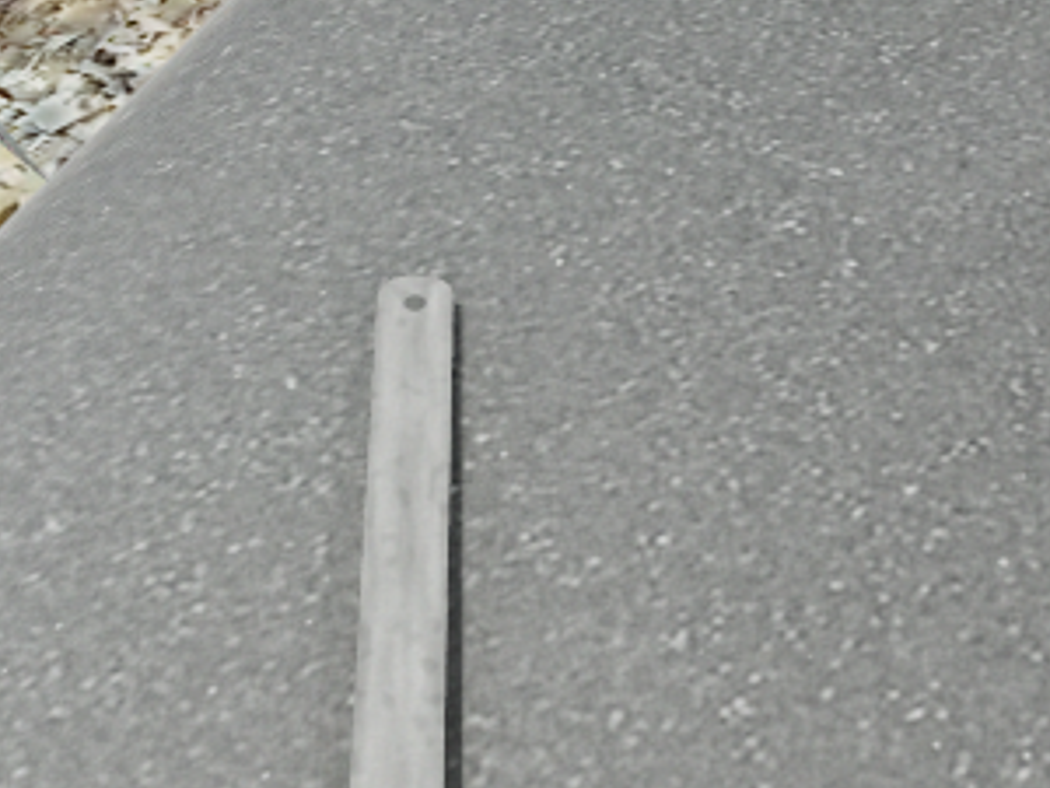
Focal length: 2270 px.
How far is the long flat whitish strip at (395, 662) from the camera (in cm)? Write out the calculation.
Physical size ≈ 1.3 cm
Endpoints: (357, 660), (444, 665)
Size in pixels = √((444 − 357)² + (665 − 660)²) = 87 px
Distance = focal length × physical size ÷ size in pixels = 2270 × 1.3 ÷ 87 = 33.9 cm
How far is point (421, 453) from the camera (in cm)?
37.1
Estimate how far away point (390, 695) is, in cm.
33.7
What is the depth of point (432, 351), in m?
0.39
